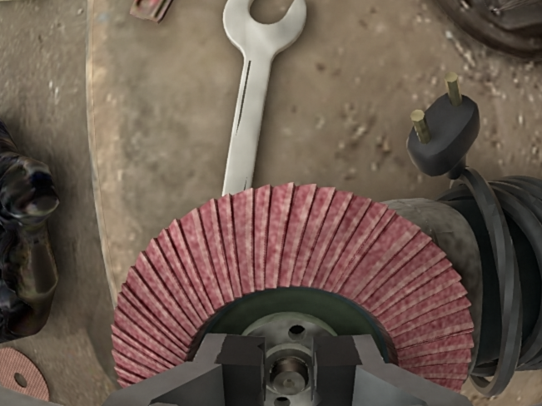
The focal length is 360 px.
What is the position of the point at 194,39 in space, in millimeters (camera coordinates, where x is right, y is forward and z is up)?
(-37, 160, 78)

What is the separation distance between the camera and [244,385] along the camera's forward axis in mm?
70

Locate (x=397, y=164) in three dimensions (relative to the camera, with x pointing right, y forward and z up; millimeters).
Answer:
(59, 161, 18)

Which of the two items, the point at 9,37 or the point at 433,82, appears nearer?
the point at 433,82

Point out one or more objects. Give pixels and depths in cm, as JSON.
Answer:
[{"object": "silver open end spanner", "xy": [249, 120], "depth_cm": 15.7}]

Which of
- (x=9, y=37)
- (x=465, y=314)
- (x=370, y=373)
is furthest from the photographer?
(x=9, y=37)

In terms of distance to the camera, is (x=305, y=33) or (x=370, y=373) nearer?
(x=370, y=373)

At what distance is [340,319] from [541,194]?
85mm

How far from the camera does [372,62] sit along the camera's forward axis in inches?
6.17

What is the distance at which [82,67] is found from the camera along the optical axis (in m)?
0.209

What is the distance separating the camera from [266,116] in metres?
0.162

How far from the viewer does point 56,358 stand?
0.235 meters

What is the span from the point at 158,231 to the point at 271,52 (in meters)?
0.099

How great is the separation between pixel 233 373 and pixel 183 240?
0.033 m

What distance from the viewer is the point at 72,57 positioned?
0.684 feet

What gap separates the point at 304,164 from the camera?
0.164 metres

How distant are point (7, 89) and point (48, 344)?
0.196m

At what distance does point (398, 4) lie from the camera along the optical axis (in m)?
0.152
